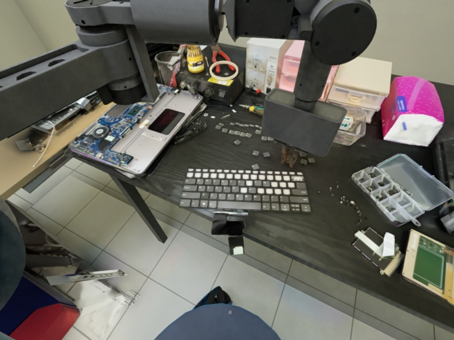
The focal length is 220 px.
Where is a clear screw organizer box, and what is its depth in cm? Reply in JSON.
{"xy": [413, 203], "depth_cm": 44.7}
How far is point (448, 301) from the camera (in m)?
0.352
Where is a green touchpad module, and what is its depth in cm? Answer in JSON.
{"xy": [420, 262], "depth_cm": 38.6}
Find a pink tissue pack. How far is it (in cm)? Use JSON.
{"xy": [411, 123], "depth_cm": 52.7}
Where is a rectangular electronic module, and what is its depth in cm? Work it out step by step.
Position in the image: (389, 260)
Edges: (367, 259), (391, 234)
Size in the image = sqrt((391 - 367)^2 + (259 - 234)^2) = 35 px
Physical size: about 6.4 cm
Depth = focal length * physical size / size in the image = 220 * 6.4 / 35 = 40.2 cm
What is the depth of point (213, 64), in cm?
68.0
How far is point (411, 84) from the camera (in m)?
0.573
